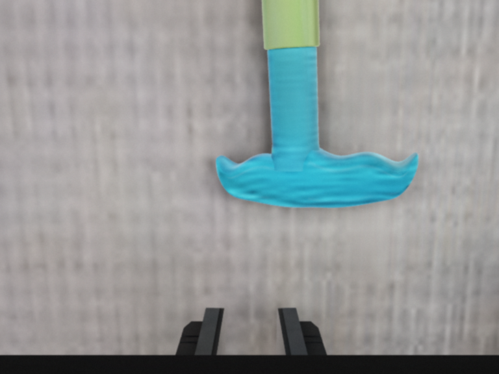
The lateral move that lines the hand up with the surface at x=292, y=65 is 1.5 cm right.
The lateral move that lines the hand up with the surface at x=14, y=89 is 9.5 cm left.
The lateral move that lines the hand up with the surface at x=334, y=156 is 3.2 cm right.
